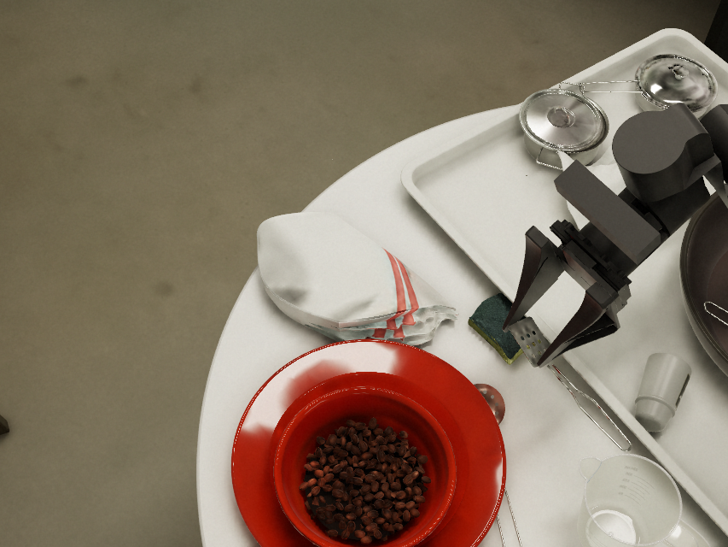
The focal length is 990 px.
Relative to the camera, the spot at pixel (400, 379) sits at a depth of 0.991 m.
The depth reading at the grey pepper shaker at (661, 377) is 0.965 m.
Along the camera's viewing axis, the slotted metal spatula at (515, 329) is 0.916 m out.
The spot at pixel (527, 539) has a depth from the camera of 0.915 m.
